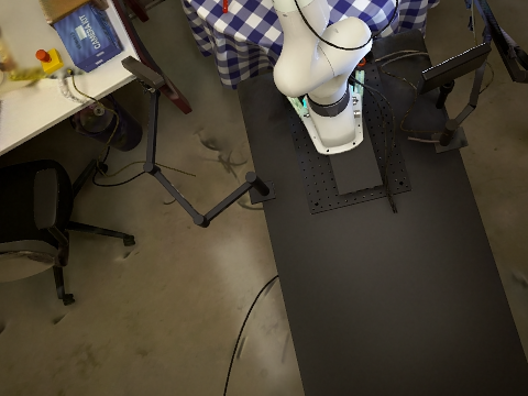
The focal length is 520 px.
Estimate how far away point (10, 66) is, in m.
1.99
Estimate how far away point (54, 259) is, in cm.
206.1
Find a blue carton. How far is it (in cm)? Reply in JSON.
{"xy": [88, 43], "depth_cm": 184.5}
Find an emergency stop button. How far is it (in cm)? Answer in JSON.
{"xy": [52, 64], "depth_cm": 190.7}
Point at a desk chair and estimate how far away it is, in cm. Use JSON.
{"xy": [25, 210], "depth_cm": 220.7}
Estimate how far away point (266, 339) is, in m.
2.31
